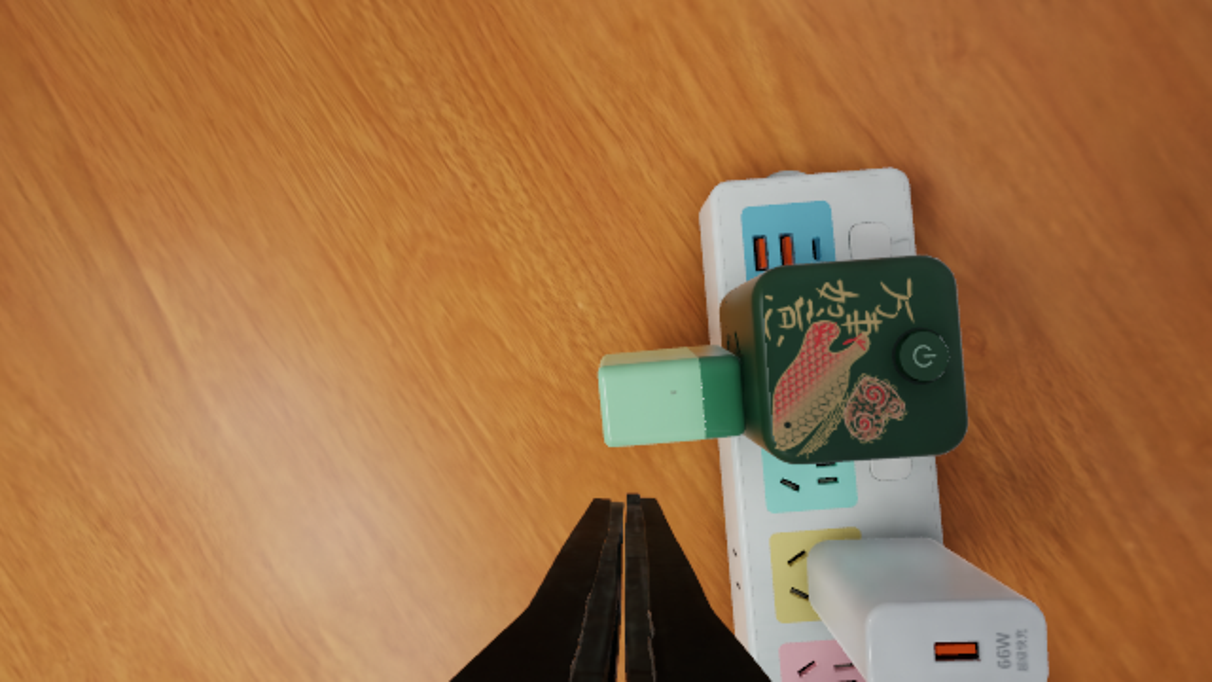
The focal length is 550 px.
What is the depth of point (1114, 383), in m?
0.237
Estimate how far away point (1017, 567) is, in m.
0.236
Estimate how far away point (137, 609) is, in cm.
23.8
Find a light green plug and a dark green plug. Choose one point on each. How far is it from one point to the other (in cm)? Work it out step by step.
Light green plug: at (631, 413), depth ~ 17.1 cm
Dark green plug: at (875, 385), depth ~ 15.2 cm
Gap across the image ~ 6.8 cm
Depth gap = 17.1 - 15.2 = 1.9 cm
Distance = sqrt(gap across the image**2 + depth gap**2) = sqrt(6.8**2 + 1.9**2) = 7.1 cm
